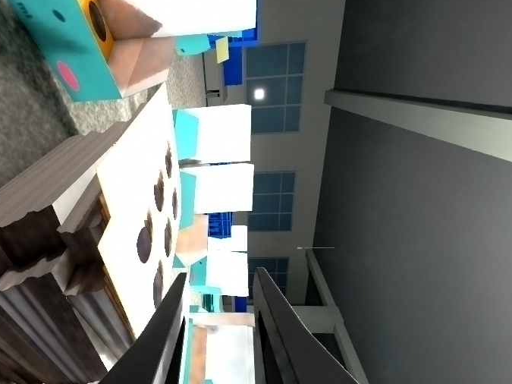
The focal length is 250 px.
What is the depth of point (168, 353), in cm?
6.4
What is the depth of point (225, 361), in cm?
78.5
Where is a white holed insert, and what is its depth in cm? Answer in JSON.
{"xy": [117, 184], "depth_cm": 12.6}
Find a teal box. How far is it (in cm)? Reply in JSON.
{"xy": [230, 270], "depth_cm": 111.1}
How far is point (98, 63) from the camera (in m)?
0.265
